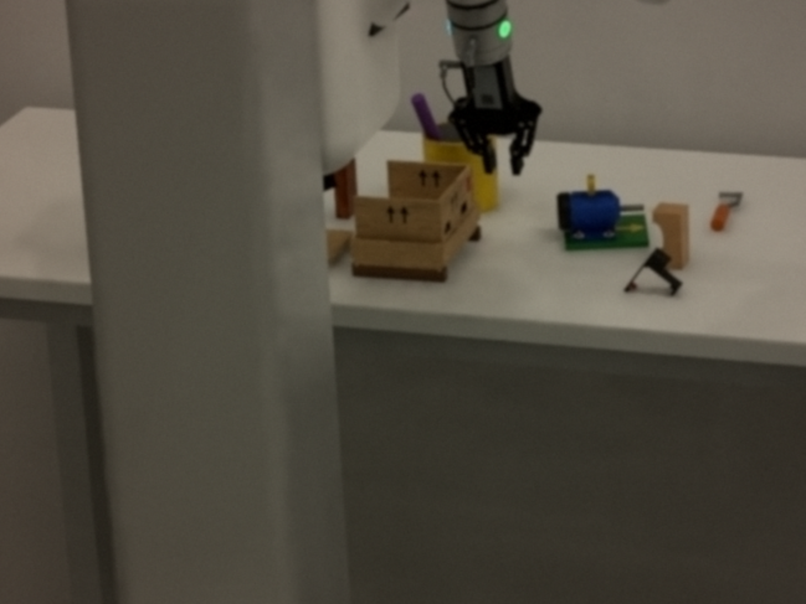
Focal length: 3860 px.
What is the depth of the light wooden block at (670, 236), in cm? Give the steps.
Real size ≈ 6.4 cm
Opposite edges: (670, 203), (670, 268)
Size in pixels = 268 - 203 = 65 px
Depth = focal length * real size / size in pixels = 3860 * 6.4 / 65 = 380.1 cm
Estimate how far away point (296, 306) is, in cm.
330.7
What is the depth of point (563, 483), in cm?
432.3
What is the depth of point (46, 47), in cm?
435.3
